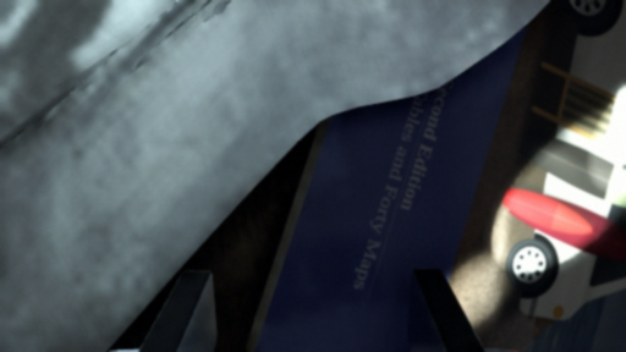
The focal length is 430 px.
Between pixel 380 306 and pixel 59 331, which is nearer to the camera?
pixel 59 331

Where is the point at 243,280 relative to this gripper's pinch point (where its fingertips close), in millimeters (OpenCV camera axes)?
(-21, 0, 19)

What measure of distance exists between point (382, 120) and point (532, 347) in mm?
92

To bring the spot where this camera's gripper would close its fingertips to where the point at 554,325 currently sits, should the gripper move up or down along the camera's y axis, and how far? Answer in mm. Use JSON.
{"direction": "down", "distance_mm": 18}

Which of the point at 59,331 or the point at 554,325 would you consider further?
the point at 554,325

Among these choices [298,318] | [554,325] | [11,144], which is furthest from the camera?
[554,325]

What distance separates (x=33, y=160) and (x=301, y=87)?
0.064 metres

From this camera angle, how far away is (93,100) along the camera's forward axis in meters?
0.099

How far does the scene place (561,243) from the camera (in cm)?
14.4

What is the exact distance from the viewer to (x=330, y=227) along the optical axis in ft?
0.399

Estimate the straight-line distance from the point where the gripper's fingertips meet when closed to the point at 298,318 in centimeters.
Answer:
1.0

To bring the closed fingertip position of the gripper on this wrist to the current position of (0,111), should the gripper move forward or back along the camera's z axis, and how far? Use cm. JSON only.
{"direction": "back", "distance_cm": 2.2}

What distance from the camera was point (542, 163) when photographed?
141mm

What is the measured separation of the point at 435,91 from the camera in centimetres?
12.9

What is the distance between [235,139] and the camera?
107 millimetres

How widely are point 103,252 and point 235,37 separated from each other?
0.059 m

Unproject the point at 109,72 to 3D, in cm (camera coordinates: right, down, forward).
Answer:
(-4.7, -2.4, 9.9)

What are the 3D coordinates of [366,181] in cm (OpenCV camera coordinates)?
(1.5, 0.2, 12.4)

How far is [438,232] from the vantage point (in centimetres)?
13.1

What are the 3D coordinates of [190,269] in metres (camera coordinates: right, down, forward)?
(-0.035, 0.027, 0.124)

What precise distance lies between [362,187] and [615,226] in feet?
0.316

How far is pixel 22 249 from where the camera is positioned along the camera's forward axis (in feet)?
0.315

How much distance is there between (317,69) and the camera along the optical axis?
111 mm

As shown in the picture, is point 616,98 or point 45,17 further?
point 616,98

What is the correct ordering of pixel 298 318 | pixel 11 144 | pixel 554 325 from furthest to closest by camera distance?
pixel 554 325 > pixel 298 318 > pixel 11 144

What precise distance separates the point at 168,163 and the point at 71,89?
26mm
